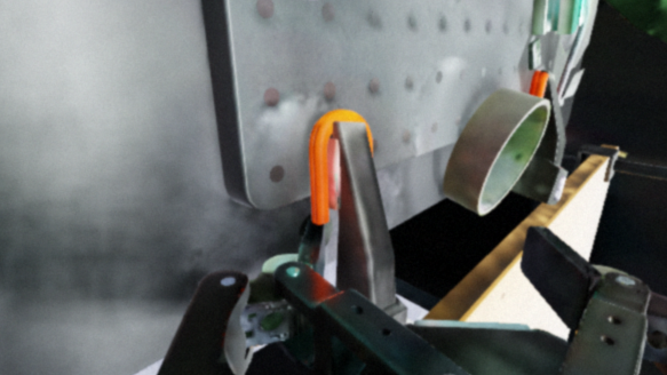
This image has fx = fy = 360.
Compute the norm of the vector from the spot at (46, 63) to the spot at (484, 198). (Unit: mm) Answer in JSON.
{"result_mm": 247}
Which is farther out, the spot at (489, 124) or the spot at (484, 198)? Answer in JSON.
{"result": "spot at (484, 198)"}
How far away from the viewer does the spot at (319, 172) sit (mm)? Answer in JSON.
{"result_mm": 125}
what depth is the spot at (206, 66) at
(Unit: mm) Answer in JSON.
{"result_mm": 108}
